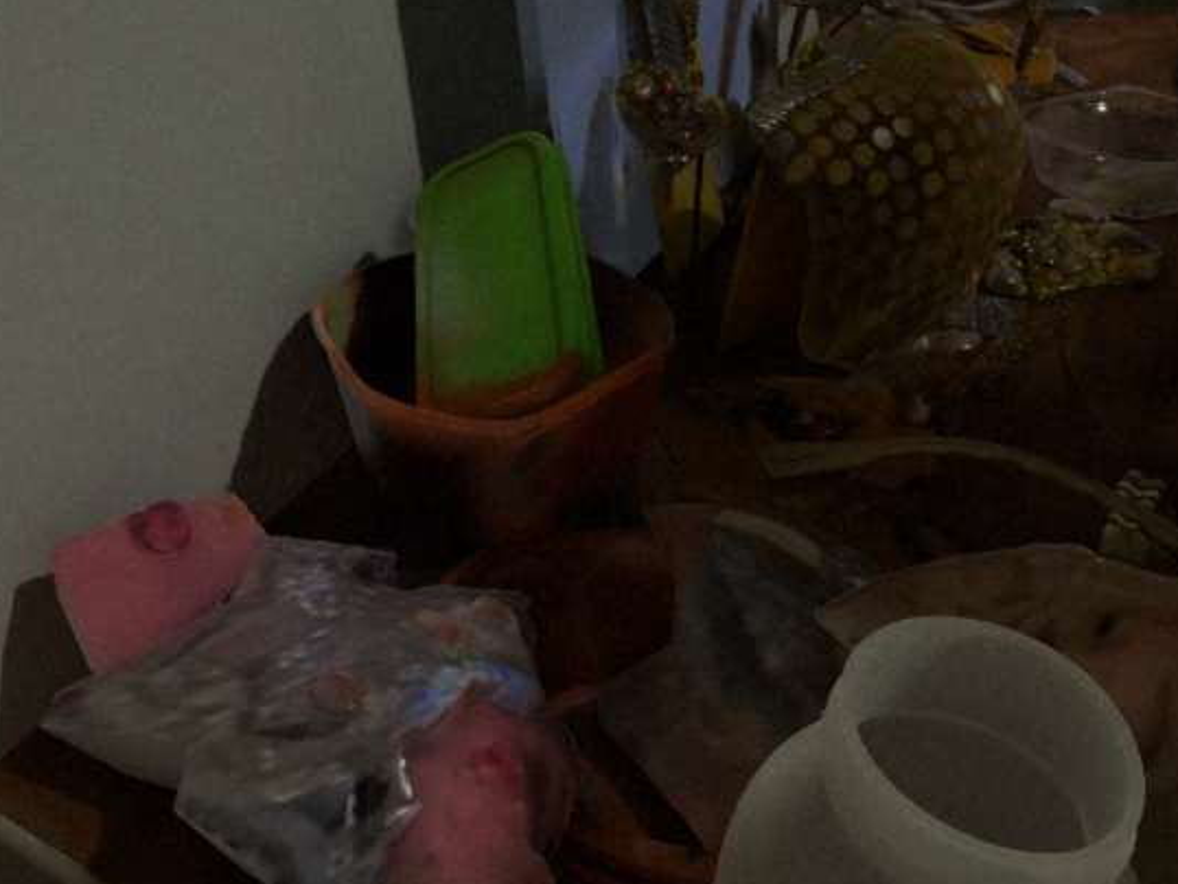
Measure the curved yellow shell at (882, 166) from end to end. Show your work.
Real span ≈ 17.2 cm
Edge pixels: (855, 371), (902, 20)
Span in the image = √((902 − 855)² + (371 − 20)²) = 354 px
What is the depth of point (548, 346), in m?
0.345
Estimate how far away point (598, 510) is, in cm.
38.2
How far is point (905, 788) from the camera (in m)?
0.219
